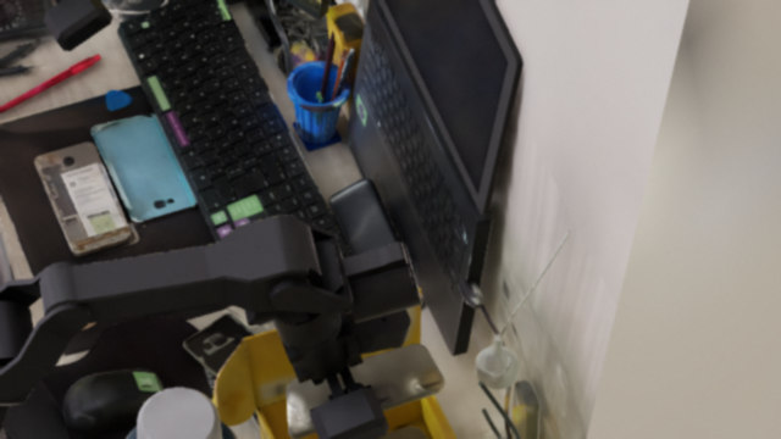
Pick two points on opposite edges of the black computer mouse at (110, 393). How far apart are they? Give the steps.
Physical span ≈ 5.9 cm
Opposite edges: (105, 372), (120, 428)
Span in the image = sqrt((120 - 105)^2 + (428 - 372)^2) = 58 px
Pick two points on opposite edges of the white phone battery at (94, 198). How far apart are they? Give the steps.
Physical span ≈ 4.2 cm
Opposite edges: (75, 207), (110, 192)
Span in the image = sqrt((110 - 75)^2 + (207 - 192)^2) = 38 px
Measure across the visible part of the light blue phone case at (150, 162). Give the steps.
Physical span ≈ 7.5 cm
Opposite edges: (113, 180), (173, 152)
Span in the image = sqrt((173 - 113)^2 + (180 - 152)^2) = 66 px
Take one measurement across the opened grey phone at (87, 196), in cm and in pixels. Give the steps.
Physical span ≈ 6.9 cm
Opposite edges: (53, 210), (112, 186)
Span in the image = sqrt((112 - 53)^2 + (210 - 186)^2) = 64 px
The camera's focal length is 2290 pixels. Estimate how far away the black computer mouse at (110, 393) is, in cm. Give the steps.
Distance = focal length * physical span / span in the image = 2290 * 5.9 / 58 = 232.9 cm
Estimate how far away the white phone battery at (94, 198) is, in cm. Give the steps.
Distance = focal length * physical span / span in the image = 2290 * 4.2 / 38 = 253.1 cm
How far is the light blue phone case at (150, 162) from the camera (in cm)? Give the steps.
Distance = focal length * physical span / span in the image = 2290 * 7.5 / 66 = 260.2 cm
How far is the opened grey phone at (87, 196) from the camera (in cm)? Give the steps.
Distance = focal length * physical span / span in the image = 2290 * 6.9 / 64 = 246.9 cm
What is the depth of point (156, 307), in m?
1.916
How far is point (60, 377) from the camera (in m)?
2.364
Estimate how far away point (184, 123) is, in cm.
255.2
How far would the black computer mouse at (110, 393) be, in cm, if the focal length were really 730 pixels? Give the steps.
Distance = focal length * physical span / span in the image = 730 * 5.9 / 58 = 74.3 cm
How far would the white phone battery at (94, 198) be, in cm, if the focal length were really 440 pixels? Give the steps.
Distance = focal length * physical span / span in the image = 440 * 4.2 / 38 = 48.6 cm
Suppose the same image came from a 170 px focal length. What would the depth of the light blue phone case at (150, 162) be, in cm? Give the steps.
Distance = focal length * physical span / span in the image = 170 * 7.5 / 66 = 19.3 cm
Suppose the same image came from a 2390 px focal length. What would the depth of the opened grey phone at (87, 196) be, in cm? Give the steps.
Distance = focal length * physical span / span in the image = 2390 * 6.9 / 64 = 257.7 cm
